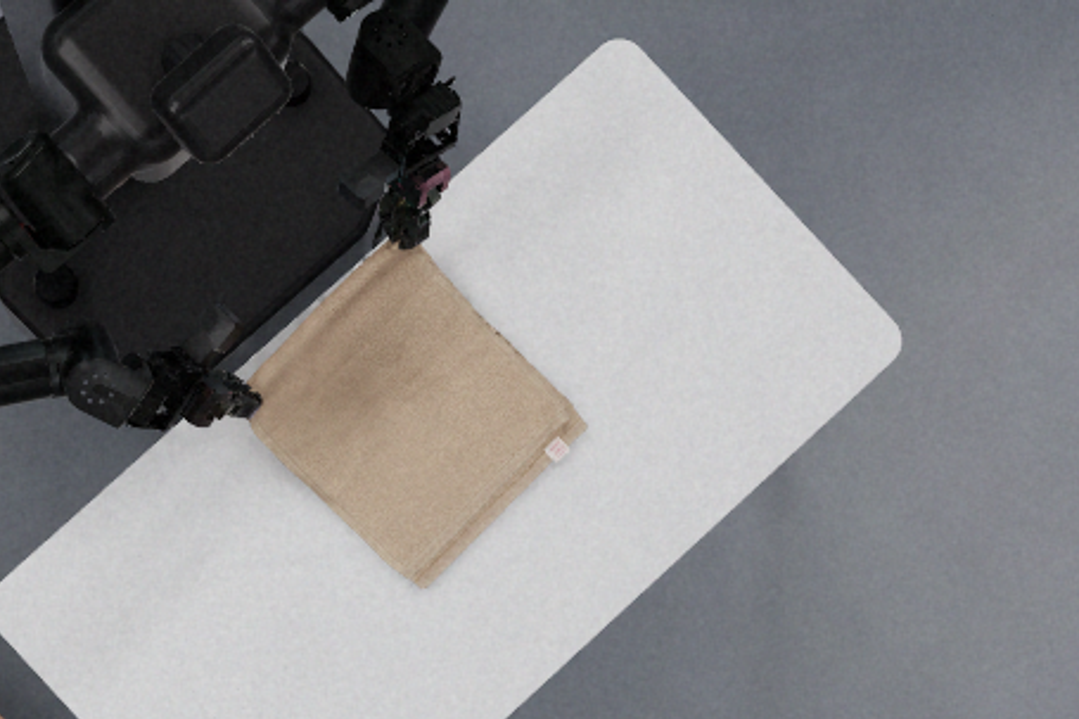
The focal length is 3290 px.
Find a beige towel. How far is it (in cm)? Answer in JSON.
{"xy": [390, 402], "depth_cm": 449.6}
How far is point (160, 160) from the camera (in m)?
3.980
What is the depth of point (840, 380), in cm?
457.2
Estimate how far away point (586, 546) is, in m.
4.520
